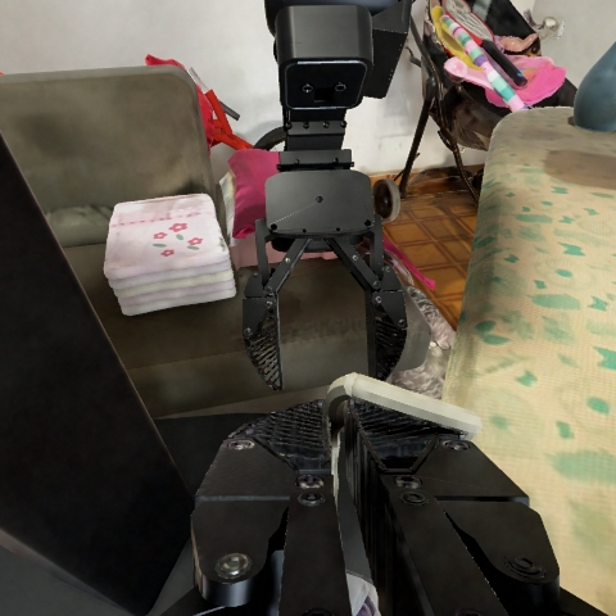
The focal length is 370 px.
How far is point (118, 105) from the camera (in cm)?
92.0
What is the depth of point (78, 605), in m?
0.52
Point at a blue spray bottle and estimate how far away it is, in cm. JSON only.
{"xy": [597, 99], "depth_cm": 49.3}
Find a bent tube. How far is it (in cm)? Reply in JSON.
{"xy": [386, 392], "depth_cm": 8.5}
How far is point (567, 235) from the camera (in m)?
0.31
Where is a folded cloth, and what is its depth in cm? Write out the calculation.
Position in the image: (194, 289)
Opposite edges: (119, 303), (234, 283)
Apparent size = sqrt((234 - 119)**2 + (303 - 283)**2) = 117 px
Physical size ~ 25.1 cm
Depth = focal length * physical size / apparent size = 370 * 25.1 / 117 = 79.4 cm
